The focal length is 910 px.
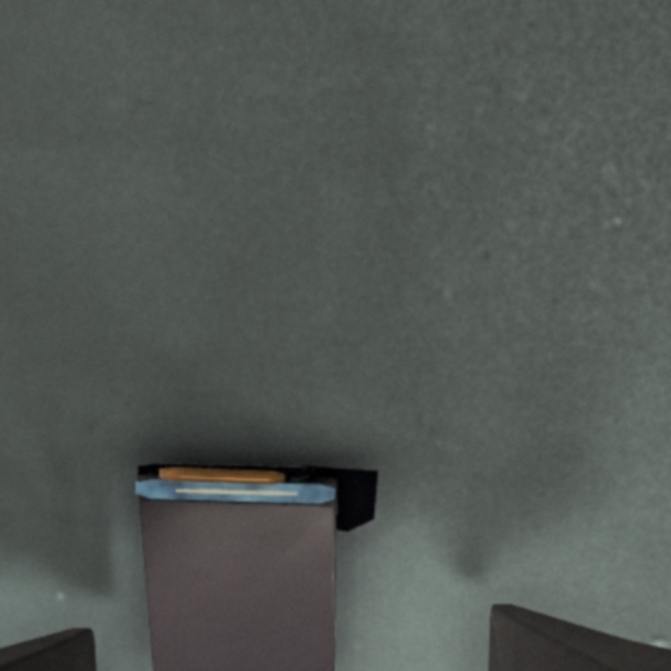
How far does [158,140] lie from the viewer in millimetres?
120

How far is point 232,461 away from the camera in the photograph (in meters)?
0.128

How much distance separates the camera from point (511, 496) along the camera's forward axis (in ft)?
0.419

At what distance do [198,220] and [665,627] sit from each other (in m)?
0.088

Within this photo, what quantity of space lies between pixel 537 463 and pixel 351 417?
27 millimetres

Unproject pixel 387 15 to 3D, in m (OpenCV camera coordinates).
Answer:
(0.007, -0.041, 0.116)

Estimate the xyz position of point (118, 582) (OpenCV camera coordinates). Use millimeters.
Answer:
(-31, 36, 132)

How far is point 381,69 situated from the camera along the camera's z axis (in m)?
0.117

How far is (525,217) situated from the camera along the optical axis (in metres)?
0.120

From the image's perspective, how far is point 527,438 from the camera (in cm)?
12.6

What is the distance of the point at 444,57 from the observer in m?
0.117

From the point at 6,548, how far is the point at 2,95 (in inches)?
2.47

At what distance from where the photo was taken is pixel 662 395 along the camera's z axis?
4.90 inches

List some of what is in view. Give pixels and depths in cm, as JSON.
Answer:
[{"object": "dark display module", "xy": [258, 591], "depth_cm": 12.6}]

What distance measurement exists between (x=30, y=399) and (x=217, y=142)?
0.144 ft
